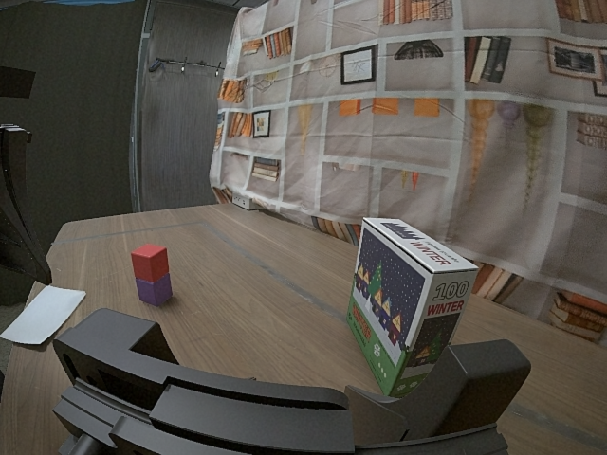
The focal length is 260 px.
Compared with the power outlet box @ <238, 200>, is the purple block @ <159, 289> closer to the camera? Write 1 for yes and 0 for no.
1

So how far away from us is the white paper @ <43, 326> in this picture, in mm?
about 226 millimeters

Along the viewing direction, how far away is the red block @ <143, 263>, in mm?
about 322 millimeters

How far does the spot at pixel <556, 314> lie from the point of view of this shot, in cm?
about 31.5 centimeters

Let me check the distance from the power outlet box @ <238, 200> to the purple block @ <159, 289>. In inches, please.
about 26.6 inches

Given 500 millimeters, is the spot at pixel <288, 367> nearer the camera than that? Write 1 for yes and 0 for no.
1

